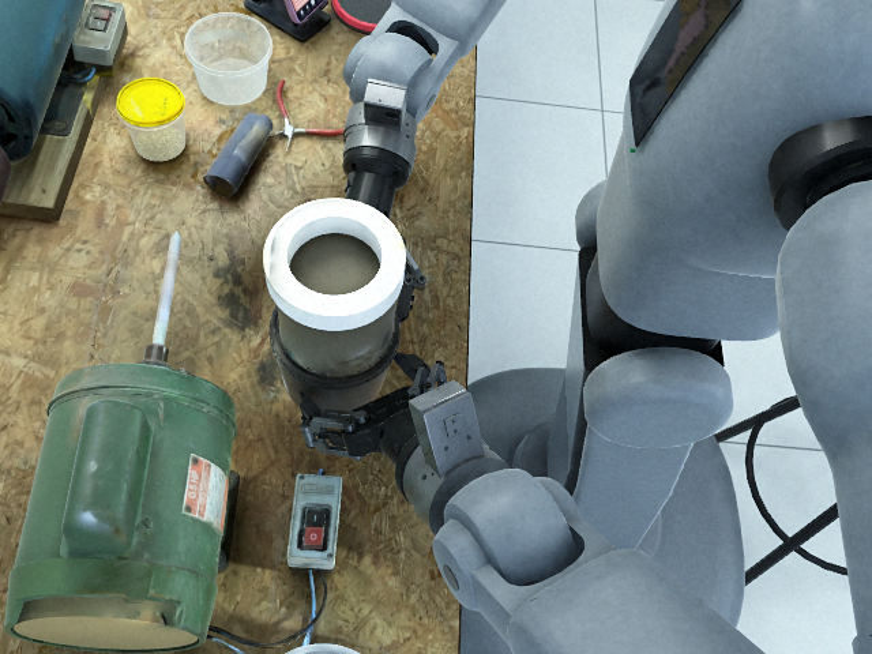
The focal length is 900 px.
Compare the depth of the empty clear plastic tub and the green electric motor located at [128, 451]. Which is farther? the empty clear plastic tub
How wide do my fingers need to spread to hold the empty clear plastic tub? roughly 10.0 cm
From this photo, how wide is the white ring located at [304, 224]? roughly 11.3 cm
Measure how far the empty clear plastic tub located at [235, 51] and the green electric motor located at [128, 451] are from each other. roughly 67.6 cm
